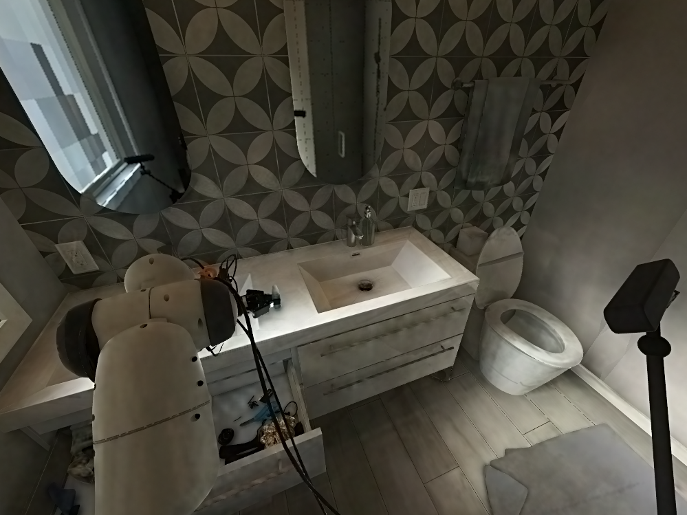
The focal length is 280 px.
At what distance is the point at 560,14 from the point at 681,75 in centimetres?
52.1

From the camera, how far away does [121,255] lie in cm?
107.7

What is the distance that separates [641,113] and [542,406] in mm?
1504

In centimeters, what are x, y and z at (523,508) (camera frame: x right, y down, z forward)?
(76.8, 106.4, 118.9)

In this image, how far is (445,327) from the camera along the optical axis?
120.6 cm

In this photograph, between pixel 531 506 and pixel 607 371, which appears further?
pixel 607 371

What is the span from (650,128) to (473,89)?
79.7cm

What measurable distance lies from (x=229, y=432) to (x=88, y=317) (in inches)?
27.52

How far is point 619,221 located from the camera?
1.37m

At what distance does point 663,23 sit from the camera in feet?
3.66

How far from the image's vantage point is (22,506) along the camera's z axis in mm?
732

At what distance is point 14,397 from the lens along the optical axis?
73.2 cm

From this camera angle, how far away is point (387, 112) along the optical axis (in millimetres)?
1150

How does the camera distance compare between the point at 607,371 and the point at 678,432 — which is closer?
the point at 678,432

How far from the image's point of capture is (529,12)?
45.09 inches

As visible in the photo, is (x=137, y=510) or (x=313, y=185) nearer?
(x=137, y=510)

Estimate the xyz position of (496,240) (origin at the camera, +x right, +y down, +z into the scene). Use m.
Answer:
(0.851, -0.093, 1.554)
